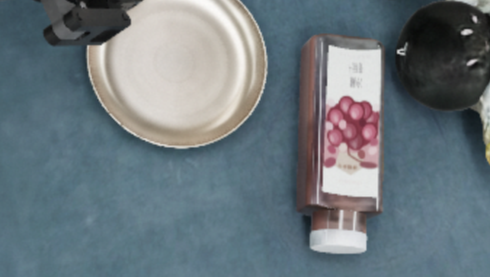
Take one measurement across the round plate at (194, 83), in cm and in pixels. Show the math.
Real size ≈ 13.7 cm
Edges: (124, 128), (241, 3)
Size in the image = √((241 − 124)² + (128 − 3)²) = 171 px
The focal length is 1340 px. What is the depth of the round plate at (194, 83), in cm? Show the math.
Distance = focal length × real size / size in the image = 1340 × 13.7 / 171 = 107.4 cm
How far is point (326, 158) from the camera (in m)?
0.980
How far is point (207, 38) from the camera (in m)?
1.035
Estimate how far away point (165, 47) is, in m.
1.028
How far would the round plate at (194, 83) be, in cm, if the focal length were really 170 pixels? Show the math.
Distance = focal length × real size / size in the image = 170 × 13.7 / 171 = 13.6 cm
